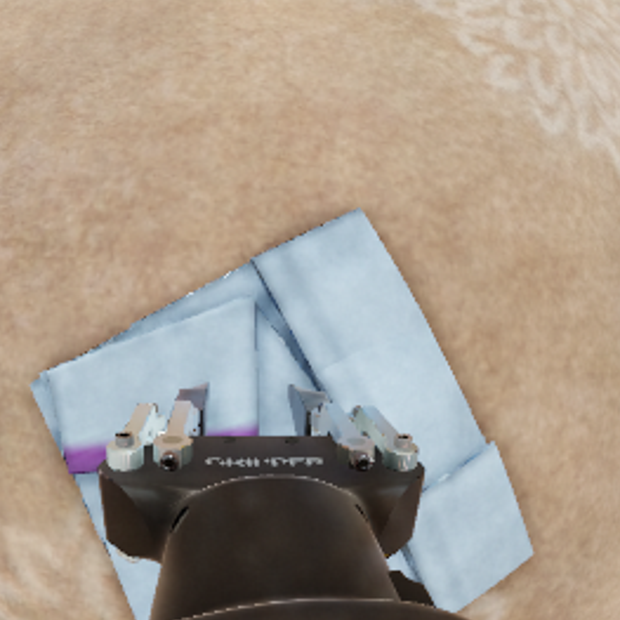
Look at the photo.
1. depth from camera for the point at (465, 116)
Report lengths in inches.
12.5 inches
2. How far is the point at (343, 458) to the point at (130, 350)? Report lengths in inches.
5.9 inches
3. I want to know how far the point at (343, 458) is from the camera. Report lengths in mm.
123 millimetres
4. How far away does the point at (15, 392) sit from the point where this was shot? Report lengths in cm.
22.2 centimetres
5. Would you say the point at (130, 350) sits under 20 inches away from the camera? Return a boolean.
true
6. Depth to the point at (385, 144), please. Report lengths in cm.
29.7 centimetres
